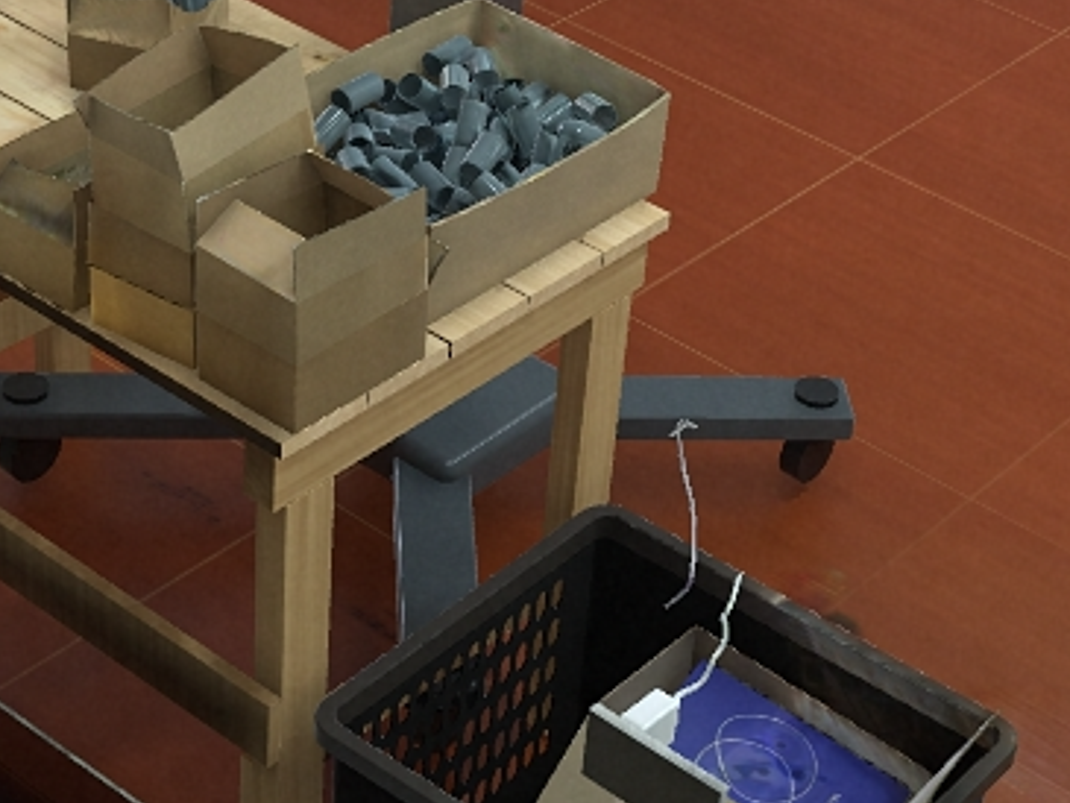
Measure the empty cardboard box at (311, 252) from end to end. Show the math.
Actual span ≈ 21.7 cm
Endpoints: (197, 305), (424, 201)
Span in pixels = sqrt((424 - 197)^2 + (305 - 201)^2) = 250 px
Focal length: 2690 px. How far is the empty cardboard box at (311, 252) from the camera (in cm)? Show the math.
Depth = focal length * actual span / span in pixels = 2690 * 21.7 / 250 = 233.5 cm
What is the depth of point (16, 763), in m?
2.891
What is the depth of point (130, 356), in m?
2.417
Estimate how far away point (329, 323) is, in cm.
229.9
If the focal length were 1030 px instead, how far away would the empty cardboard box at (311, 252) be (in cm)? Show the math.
Depth = focal length * actual span / span in pixels = 1030 * 21.7 / 250 = 89.4 cm
